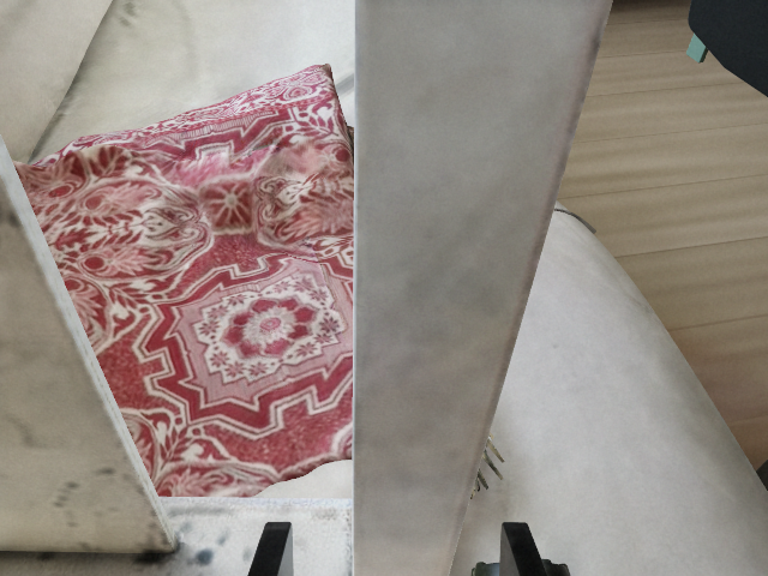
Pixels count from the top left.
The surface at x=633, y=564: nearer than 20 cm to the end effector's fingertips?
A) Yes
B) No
B
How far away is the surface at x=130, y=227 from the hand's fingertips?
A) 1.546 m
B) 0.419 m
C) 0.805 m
B
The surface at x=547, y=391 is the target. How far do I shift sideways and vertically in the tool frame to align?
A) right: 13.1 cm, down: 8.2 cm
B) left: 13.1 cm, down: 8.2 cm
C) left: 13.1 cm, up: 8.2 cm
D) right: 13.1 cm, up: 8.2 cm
A
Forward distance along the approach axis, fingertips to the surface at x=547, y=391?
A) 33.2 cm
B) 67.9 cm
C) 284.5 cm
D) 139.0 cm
A
